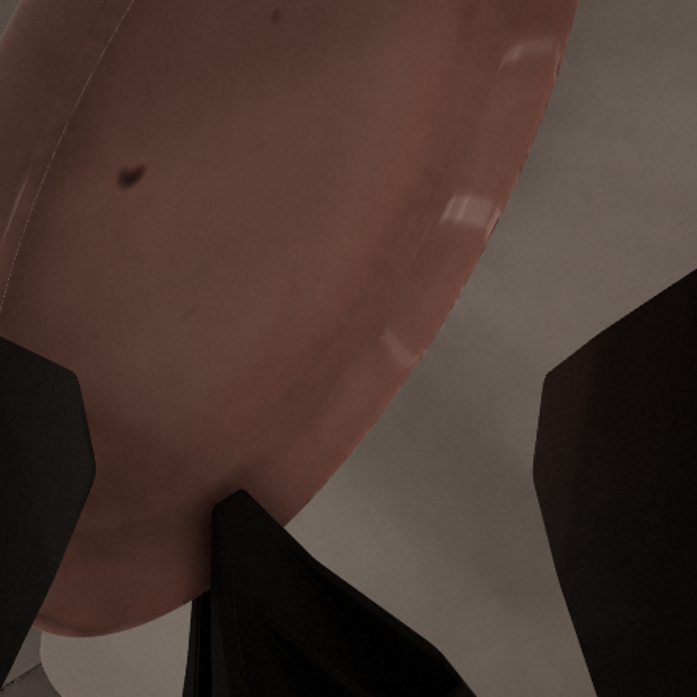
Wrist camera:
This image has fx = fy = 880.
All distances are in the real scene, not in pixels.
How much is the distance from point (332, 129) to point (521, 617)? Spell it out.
Two hundred sixty-eight millimetres

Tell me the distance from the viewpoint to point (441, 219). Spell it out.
Two hundred seventy-eight millimetres

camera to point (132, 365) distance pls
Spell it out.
One hundred eighty-five millimetres

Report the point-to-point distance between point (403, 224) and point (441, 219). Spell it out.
Fourteen millimetres

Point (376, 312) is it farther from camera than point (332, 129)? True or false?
True

